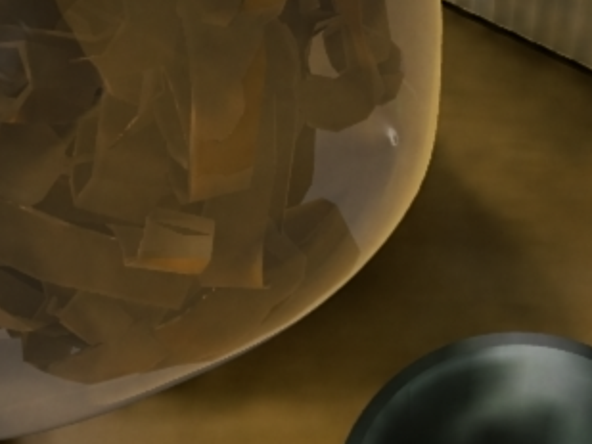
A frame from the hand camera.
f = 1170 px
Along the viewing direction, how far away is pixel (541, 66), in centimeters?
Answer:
approx. 31.5 centimetres
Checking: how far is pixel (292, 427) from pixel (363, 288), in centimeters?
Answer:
approx. 3.9 centimetres
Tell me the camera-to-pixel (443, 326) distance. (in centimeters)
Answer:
approx. 27.1 centimetres
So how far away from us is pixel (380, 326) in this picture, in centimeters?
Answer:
approx. 27.2 centimetres
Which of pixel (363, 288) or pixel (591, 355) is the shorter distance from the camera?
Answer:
pixel (591, 355)
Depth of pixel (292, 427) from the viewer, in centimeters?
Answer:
approx. 25.9 centimetres
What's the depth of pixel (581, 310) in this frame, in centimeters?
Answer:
approx. 27.0 centimetres
